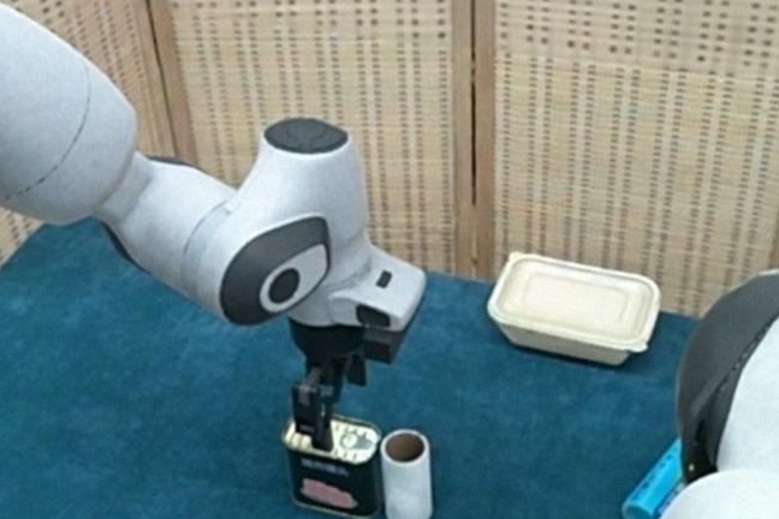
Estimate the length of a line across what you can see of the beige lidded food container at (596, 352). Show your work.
True size ≈ 14.2 cm
Opposite edges: (502, 331), (626, 357)
Apparent size = √((626 - 502)² + (357 - 331)²) = 127 px
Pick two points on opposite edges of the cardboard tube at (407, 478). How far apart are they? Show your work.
True size ≈ 4.6 cm
Opposite edges: (383, 480), (430, 478)
Apparent size = √((430 - 383)² + (480 - 478)²) = 47 px
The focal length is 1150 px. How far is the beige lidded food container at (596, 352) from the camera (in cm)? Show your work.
Depth = focal length · true size / apparent size = 1150 · 14.2 / 127 = 128.6 cm
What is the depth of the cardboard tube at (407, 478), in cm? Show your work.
Depth = focal length · true size / apparent size = 1150 · 4.6 / 47 = 112.6 cm
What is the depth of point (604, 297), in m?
1.339
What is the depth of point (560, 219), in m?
1.837
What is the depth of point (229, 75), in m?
1.815
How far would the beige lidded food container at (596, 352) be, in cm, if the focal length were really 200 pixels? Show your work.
Depth = focal length · true size / apparent size = 200 · 14.2 / 127 = 22.4 cm
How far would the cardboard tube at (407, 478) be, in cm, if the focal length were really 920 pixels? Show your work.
Depth = focal length · true size / apparent size = 920 · 4.6 / 47 = 90.0 cm
